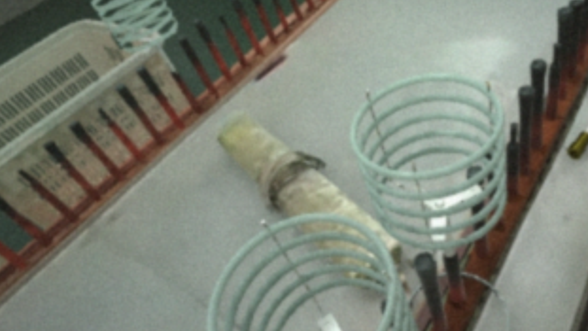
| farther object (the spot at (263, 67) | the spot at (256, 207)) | the spot at (263, 67) |
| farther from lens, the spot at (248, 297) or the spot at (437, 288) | the spot at (248, 297) |
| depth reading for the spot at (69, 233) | 83.8 cm |
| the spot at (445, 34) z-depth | 88.5 cm |
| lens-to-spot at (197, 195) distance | 79.8 cm |
